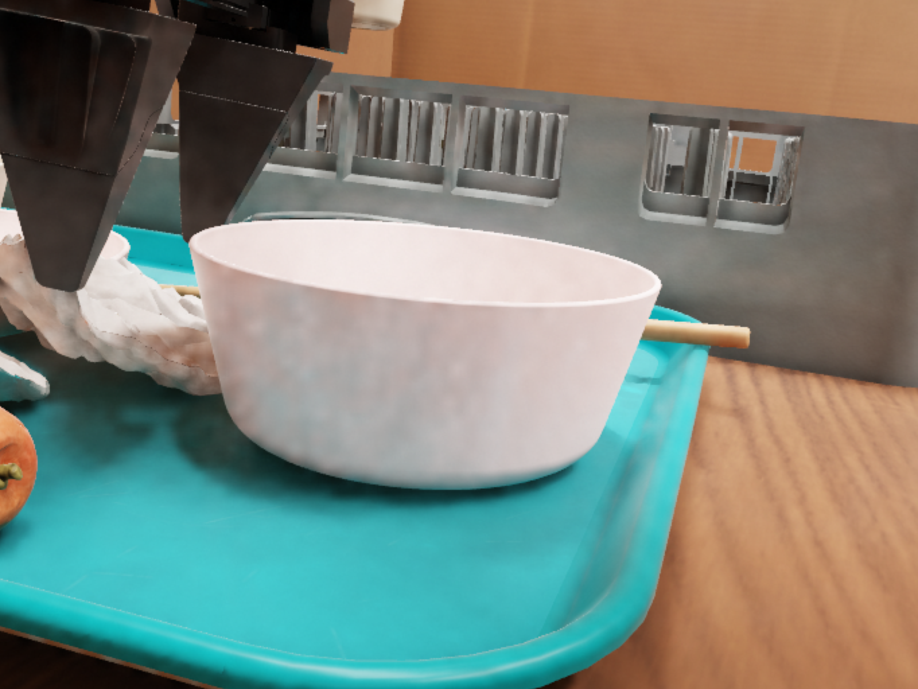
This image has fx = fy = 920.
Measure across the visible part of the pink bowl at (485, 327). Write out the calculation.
True size ≈ 9.6 cm
Edges: (210, 339), (625, 374)
Size in the image = √((625 - 210)² + (374 - 339)²) = 416 px
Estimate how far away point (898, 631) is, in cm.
18.0
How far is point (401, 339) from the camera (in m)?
0.184
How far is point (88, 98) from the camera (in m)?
0.207
